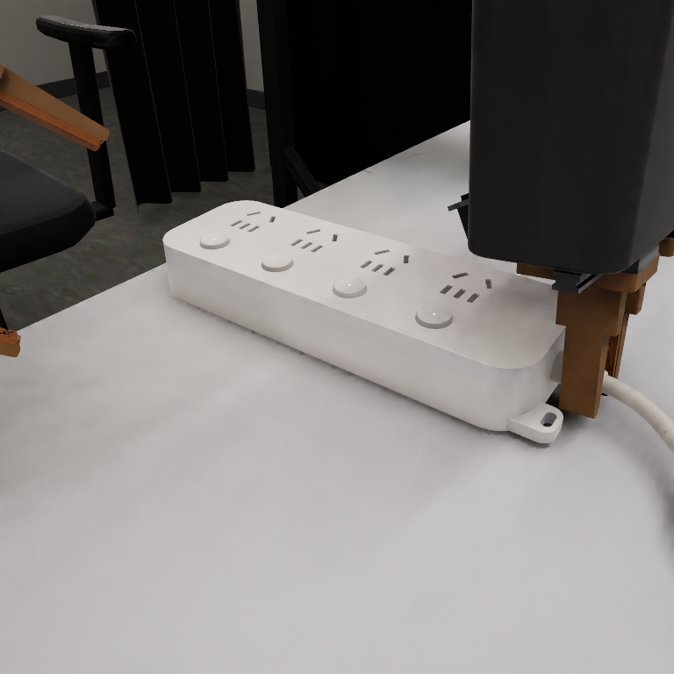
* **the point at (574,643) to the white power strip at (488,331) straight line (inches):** 4
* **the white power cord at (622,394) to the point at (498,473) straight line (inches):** 2
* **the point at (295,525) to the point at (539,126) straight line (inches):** 6
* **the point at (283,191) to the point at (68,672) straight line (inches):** 67
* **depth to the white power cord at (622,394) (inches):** 9
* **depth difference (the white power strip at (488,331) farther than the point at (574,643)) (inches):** 3
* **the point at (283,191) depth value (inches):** 71
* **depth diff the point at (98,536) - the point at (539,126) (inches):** 2
